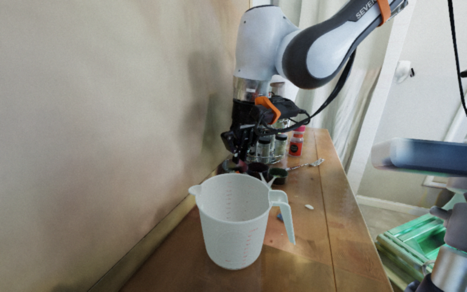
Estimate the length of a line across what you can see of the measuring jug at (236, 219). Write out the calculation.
Actual size ≈ 14.0 cm
Edge pixels: (202, 230), (288, 204)
Size in pixels = √((288 − 202)² + (230 − 204)²) = 90 px
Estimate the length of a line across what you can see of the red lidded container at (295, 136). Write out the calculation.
Actual size ≈ 10.5 cm
Edge pixels: (294, 156), (298, 131)
Size in pixels = √((298 − 294)² + (156 − 131)²) = 25 px
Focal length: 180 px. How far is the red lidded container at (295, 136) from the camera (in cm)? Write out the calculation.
Distance from the camera = focal length × actual size / size in pixels = 180 × 10.5 / 25 = 75.6 cm
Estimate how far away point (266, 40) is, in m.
0.34
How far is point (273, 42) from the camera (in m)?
0.35
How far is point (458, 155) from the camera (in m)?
0.16
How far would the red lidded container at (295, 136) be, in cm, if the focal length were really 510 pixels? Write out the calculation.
Distance from the camera = focal length × actual size / size in pixels = 510 × 10.5 / 25 = 214.2 cm
